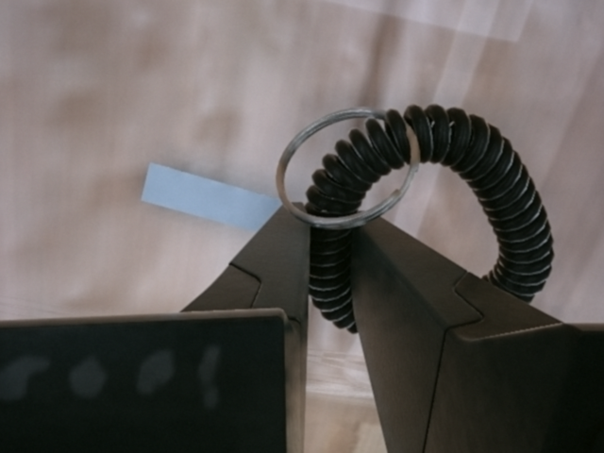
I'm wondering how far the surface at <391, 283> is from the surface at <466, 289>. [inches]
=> roughly 0.5 inches
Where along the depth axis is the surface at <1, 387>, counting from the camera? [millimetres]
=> roughly 39 millimetres
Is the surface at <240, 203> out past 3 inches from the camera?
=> yes
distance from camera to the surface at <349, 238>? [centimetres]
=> roughly 10.7 centimetres
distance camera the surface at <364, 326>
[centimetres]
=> roughly 10.0 centimetres
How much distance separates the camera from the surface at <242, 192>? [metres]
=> roughly 0.133 metres
